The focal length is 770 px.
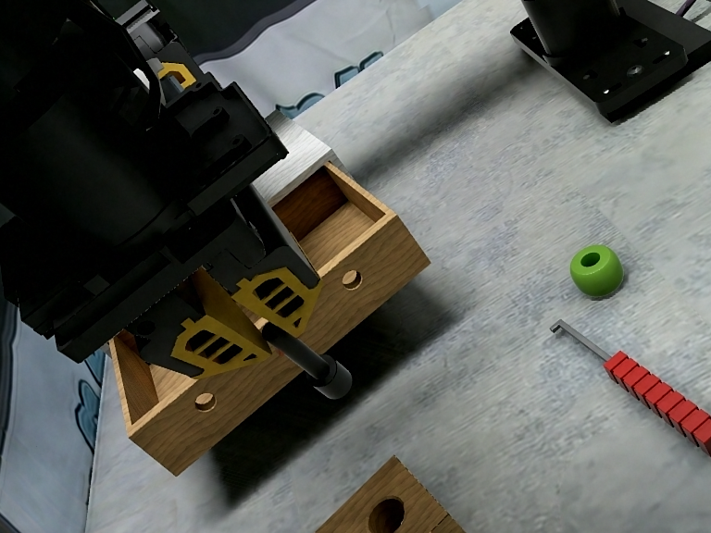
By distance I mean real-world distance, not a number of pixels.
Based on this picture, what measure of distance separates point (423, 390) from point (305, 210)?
0.169 meters

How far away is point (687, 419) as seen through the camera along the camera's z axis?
13.60 inches

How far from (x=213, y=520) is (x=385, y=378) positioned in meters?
0.142

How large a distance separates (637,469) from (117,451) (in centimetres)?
41.4

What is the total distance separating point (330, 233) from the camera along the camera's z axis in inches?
21.80

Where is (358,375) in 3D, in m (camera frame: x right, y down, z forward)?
(0.002, 0.073, 0.514)

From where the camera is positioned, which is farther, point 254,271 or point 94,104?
point 254,271

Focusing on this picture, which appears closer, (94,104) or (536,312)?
(94,104)

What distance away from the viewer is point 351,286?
456 mm

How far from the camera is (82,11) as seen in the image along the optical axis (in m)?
0.221

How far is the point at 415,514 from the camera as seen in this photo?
1.124ft

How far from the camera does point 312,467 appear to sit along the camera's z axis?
1.562 ft

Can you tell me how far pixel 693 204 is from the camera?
453 millimetres

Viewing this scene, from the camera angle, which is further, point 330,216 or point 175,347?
point 330,216

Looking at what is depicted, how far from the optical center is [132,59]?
22.3 centimetres

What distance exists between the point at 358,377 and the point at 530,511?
17.0 cm

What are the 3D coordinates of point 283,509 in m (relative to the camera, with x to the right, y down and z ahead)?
(-0.043, 0.146, 0.465)
